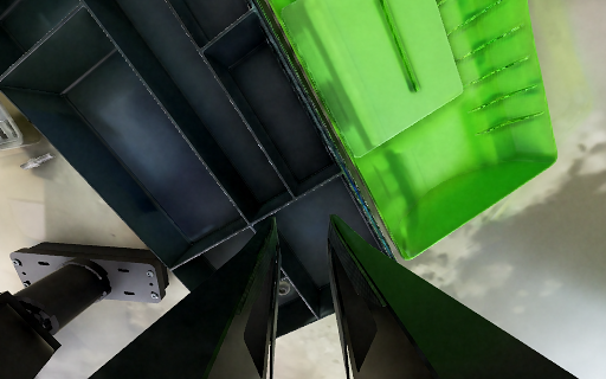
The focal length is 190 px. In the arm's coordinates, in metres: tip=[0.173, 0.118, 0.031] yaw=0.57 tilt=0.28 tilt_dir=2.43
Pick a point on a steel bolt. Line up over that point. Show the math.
Steel bolt: pixel (36, 160)
Spot straight below the gripper: (304, 187)
Error right in the image ≈ -0.345 m
Error up in the image ≈ 0.019 m
Image right, in the arm's axes = (cos(yaw), sin(yaw)) = (cos(0.57), sin(0.57)) = (0.842, 0.540)
Image up, in the arm's axes = (-sin(yaw), cos(yaw)) = (-0.540, 0.842)
Move = error right × image right + error up × image up = -0.345 × (0.842, 0.540) + 0.019 × (-0.540, 0.842) = (-0.301, -0.170) m
New position = tip + move = (0.173, 0.118) + (-0.301, -0.170) = (-0.128, -0.052) m
Length of the move = √((-0.301)² + (-0.170)²) = 0.346 m
Lined up to begin with (within 0.02 m)? 0.346 ≥ 0.02, so no
